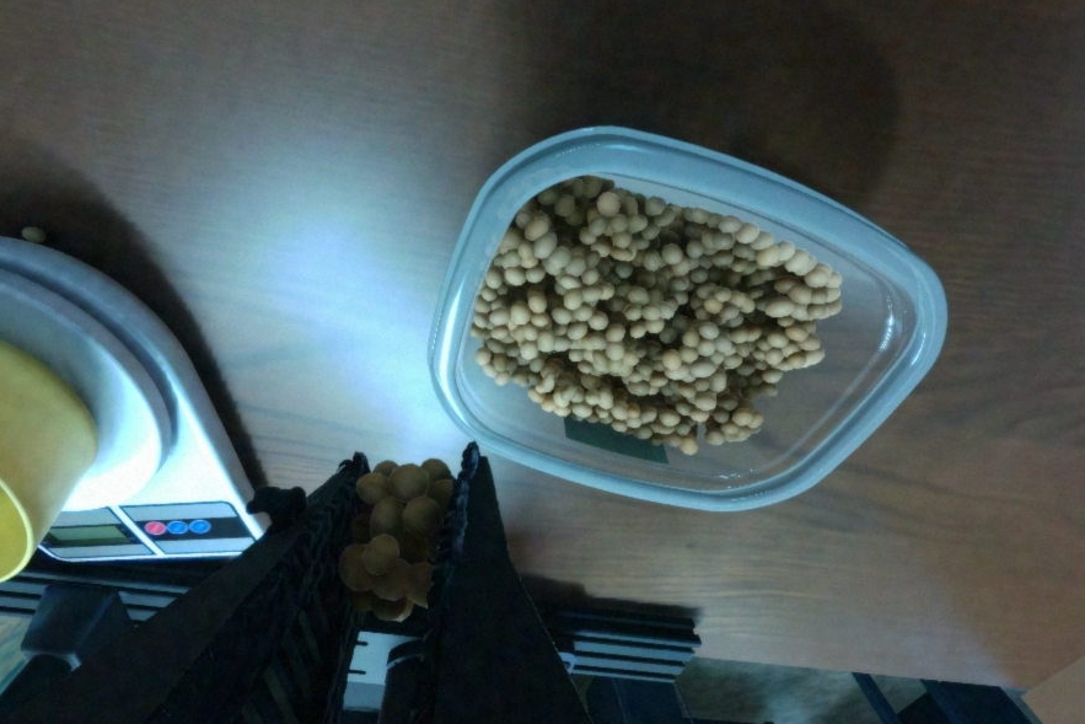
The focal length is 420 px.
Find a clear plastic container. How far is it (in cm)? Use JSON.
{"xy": [901, 338], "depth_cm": 14.0}
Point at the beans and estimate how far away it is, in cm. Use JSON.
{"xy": [734, 251], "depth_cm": 16.3}
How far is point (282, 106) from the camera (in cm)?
17.2
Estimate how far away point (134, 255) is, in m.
0.201
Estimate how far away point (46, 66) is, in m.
0.166
